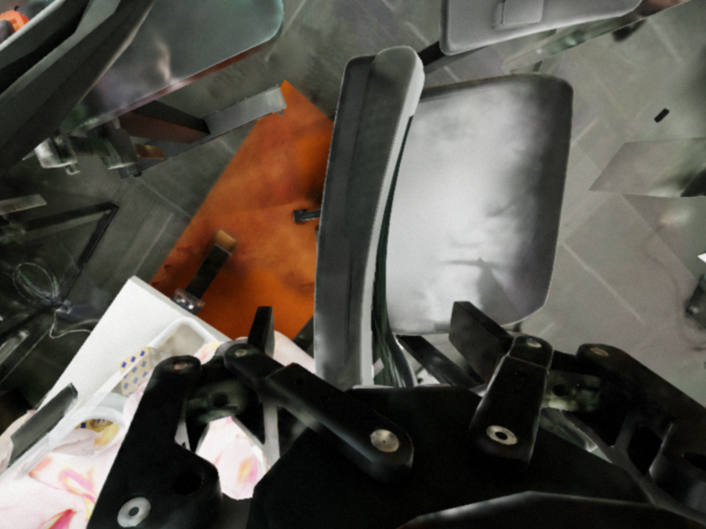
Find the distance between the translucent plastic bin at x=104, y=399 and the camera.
The camera depth at the translucent plastic bin at x=104, y=399 is 313 mm.

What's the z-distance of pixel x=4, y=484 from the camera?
Looking through the camera, pixel x=4, y=484 is about 307 mm away.

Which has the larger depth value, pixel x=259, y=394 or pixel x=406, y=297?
Between pixel x=406, y=297 and pixel x=259, y=394, the one that lies farther from the camera is pixel x=406, y=297.

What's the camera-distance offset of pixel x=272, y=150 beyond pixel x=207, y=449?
In this image, pixel x=272, y=150 is behind pixel x=207, y=449 by roughly 823 mm.

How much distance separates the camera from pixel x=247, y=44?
The estimated depth of pixel x=247, y=44 from the camera is 263 mm.

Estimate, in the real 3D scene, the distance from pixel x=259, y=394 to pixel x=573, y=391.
From pixel x=259, y=394 to pixel x=573, y=391 it is 104 mm.

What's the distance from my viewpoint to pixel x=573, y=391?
The camera depth at pixel x=573, y=391 is 120 mm.

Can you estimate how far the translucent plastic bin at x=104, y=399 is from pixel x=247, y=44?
The actual distance between pixel x=247, y=44 and the translucent plastic bin at x=104, y=399 is close to 379 mm.

